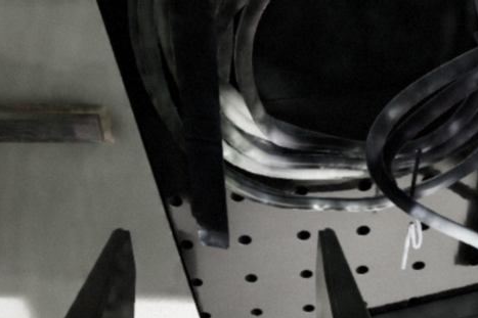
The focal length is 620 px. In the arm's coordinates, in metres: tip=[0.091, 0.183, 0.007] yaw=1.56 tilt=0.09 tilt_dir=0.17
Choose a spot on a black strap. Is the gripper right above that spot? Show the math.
Black strap: at (193, 51)
Going straight down, the gripper lands at: (232, 27)
Error right in the image ~ -0.010 m
Error up in the image ~ 0.004 m
Image right, in the arm's axes = (cos(yaw), sin(yaw)) = (cos(1.56), sin(1.56)) = (0.011, 1.000)
Image up, in the arm's axes = (-sin(yaw), cos(yaw)) = (-1.000, 0.011)
Move = error right * image right + error up * image up = -0.010 * (0.011, 1.000) + 0.004 * (-1.000, 0.011) = (-0.004, -0.010) m
New position = tip + move = (0.091, 0.183) + (-0.004, -0.010) = (0.087, 0.173) m
Length of the move = sqrt((-0.004)**2 + (-0.010)**2) = 0.011 m
Lined up (within 0.02 m)? 0.011 < 0.02, so yes
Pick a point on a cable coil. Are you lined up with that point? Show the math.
Cable coil: at (284, 147)
Going straight down, the gripper lands at: (232, 27)
Error right in the image ~ 0.016 m
Error up in the image ~ -0.042 m
Image right, in the arm's axes = (cos(yaw), sin(yaw)) = (cos(1.56), sin(1.56)) = (0.011, 1.000)
Image up, in the arm's axes = (-sin(yaw), cos(yaw)) = (-1.000, 0.011)
Move = error right * image right + error up * image up = 0.016 * (0.011, 1.000) + (-0.042) * (-1.000, 0.011) = (0.042, 0.016) m
New position = tip + move = (0.091, 0.183) + (0.042, 0.016) = (0.133, 0.199) m
Length of the move = sqrt(0.042**2 + 0.016**2) = 0.045 m
Lined up (within 0.02 m)? 0.045 >= 0.02, so no
